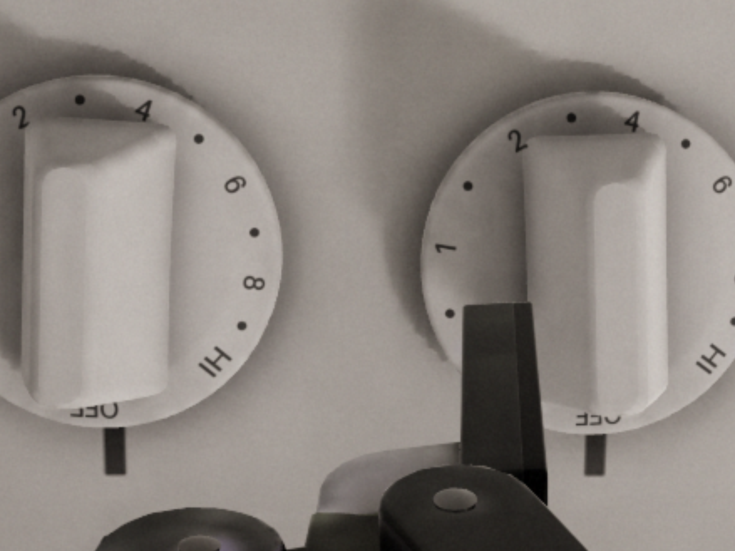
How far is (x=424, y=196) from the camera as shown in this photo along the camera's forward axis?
24.3 centimetres

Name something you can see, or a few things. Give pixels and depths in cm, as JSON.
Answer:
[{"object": "stove knob", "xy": [675, 228], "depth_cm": 23.4}]

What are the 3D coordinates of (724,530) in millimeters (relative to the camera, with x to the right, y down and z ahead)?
(57, 41, 251)

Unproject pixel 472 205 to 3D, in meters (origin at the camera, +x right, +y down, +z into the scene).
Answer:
(0.016, -0.010, 0.235)

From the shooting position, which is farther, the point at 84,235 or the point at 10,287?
the point at 10,287

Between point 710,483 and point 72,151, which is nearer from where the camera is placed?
point 72,151

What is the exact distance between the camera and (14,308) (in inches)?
9.42

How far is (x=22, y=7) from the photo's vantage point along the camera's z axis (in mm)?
240

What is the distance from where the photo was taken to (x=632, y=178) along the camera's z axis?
21.1 cm

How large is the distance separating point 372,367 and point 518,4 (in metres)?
0.059

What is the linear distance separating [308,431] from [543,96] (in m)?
0.063

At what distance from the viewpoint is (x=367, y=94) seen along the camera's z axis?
241 mm

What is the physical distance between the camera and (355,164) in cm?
24.3

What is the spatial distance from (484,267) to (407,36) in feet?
0.119

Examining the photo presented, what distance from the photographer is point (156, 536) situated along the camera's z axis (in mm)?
117

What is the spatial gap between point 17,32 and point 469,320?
112mm

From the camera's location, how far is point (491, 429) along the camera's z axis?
13.3cm

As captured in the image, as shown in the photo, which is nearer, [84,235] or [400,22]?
[84,235]
